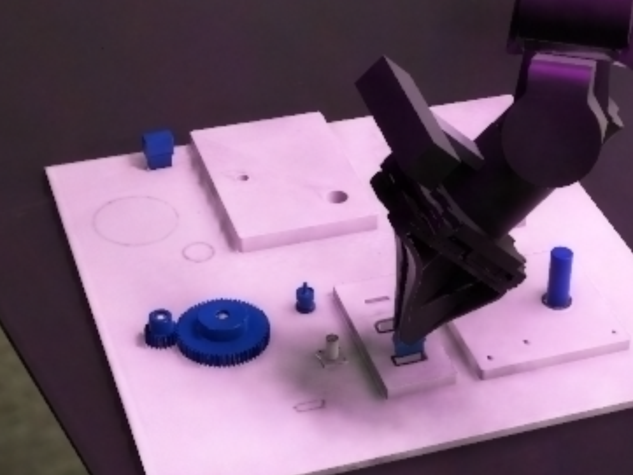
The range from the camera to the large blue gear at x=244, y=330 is 116 cm.
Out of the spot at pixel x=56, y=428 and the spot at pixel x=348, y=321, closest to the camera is the spot at pixel x=348, y=321.
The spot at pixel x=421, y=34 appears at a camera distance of 153 cm.
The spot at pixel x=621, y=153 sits 137 cm from the camera.
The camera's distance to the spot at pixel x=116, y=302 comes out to 120 cm.
